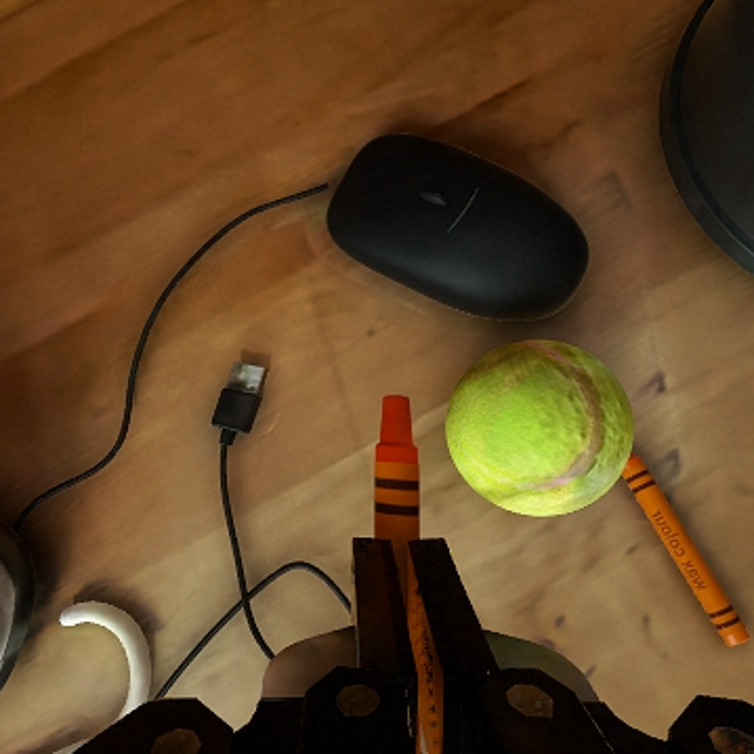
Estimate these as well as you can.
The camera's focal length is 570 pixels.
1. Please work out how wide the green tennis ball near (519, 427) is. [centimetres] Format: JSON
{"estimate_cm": 6.0}
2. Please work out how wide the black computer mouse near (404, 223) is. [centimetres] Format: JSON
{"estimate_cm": 5.9}
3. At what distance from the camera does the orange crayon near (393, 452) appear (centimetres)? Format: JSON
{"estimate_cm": 10.4}
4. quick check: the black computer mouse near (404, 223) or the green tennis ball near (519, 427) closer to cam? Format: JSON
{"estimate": "green tennis ball"}
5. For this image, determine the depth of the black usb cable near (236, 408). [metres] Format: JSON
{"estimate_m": 0.238}
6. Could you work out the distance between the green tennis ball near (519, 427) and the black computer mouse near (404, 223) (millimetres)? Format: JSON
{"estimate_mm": 96}
